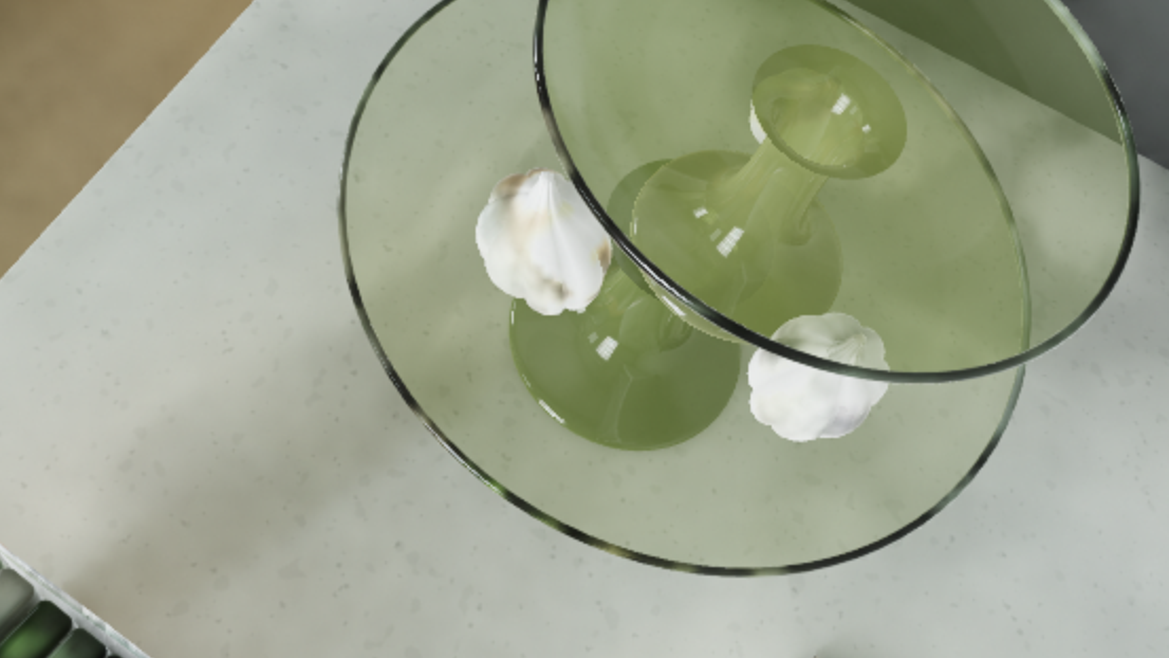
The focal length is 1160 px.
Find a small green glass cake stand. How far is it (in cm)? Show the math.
Pixel: (933, 231)
Edge pixels: (535, 24), (1139, 216)
Size in the image = √((1139 − 535)² + (216 − 24)²) = 634 px
Actual size ≈ 20.8 cm
Depth = focal length × actual size ÷ size in the image = 1160 × 20.8 ÷ 634 = 38.1 cm
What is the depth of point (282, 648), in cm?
46.1
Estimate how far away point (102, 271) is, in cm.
52.1
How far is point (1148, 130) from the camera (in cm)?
67.8
